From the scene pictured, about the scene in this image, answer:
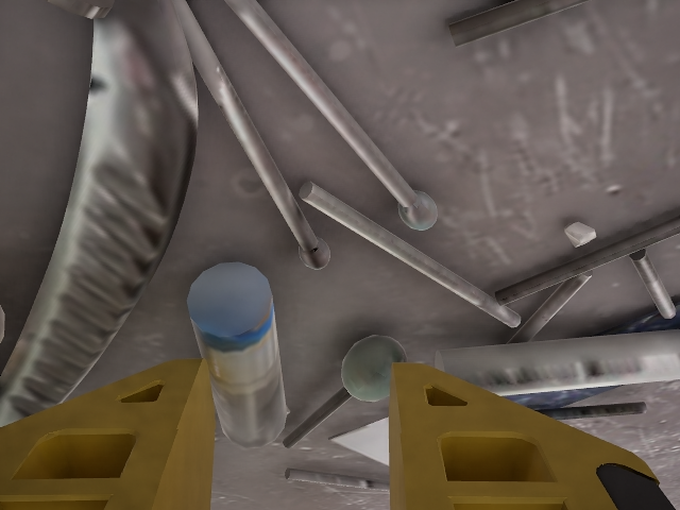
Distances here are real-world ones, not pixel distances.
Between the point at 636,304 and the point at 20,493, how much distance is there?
0.316ft

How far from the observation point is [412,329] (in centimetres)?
13.1

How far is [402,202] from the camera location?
97 millimetres

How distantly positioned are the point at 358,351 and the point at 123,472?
0.164 feet

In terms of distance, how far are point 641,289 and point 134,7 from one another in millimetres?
91

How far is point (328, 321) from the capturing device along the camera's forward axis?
126mm

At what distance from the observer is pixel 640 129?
3.82 inches

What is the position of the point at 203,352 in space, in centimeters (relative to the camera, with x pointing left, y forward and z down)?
(1.9, 11.0, 1.3)

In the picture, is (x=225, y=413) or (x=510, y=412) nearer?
(x=510, y=412)

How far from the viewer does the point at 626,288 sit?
0.13 metres

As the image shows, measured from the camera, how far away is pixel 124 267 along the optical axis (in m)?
0.10

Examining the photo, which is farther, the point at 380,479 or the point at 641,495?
the point at 380,479

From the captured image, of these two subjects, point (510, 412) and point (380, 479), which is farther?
point (380, 479)

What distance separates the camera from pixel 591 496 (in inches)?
3.06

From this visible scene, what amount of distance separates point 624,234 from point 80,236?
73mm

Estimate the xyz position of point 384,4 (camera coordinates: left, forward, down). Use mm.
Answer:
(-4, 79, -24)

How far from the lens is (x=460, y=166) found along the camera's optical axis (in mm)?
99

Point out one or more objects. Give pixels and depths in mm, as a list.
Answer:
- thin metal rod (425, 264): 110 mm
- thin round-tipped rod (417, 214): 98 mm
- small clear tube (238, 350): 106 mm
